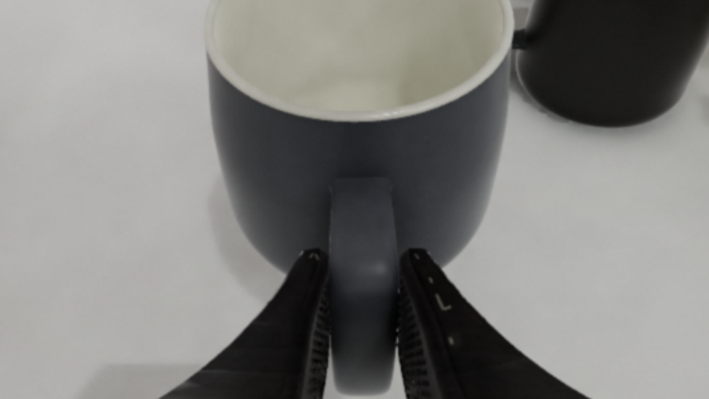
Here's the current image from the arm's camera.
What's the camera's distance to the dark grey mug at (351, 33), in millimeters? Say it as you would aloud.
=> One hundred ninety-one millimetres
What's the camera's distance to the black mug at (634, 57), in millimeters? Say it as you would aloud.
=> Two hundred fifty-eight millimetres
What's the camera's distance to the surface at (337, 270), in millimeters? Say it as you would aloud.
=> One hundred twelve millimetres
